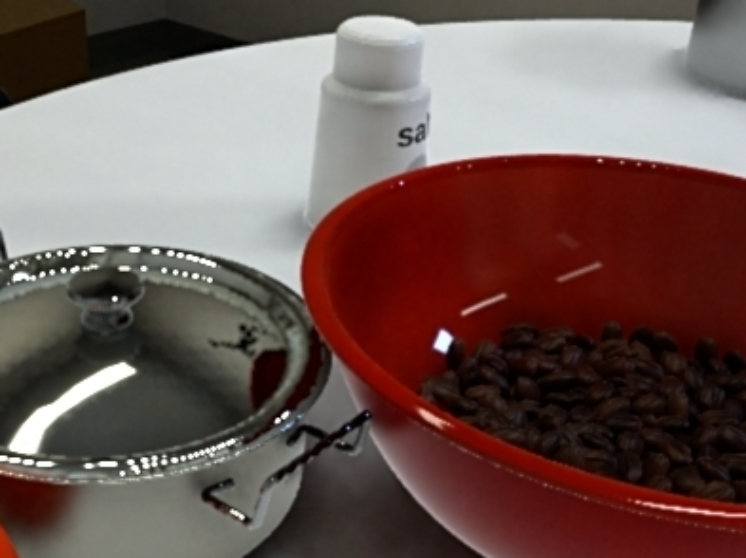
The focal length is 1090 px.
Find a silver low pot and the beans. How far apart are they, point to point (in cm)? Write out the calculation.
Silver low pot: pixel (107, 551), depth ≈ 22.0 cm
Beans: pixel (490, 391), depth ≈ 27.4 cm
Gap across the image ≈ 9.2 cm
Depth gap = 27.4 - 22.0 = 5.4 cm
Total distance = √(gap across the image² + depth gap²) = √(9.2² + 5.4²) = 10.7 cm
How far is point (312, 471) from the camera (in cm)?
27.3
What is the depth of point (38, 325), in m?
0.242
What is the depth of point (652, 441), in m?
0.257
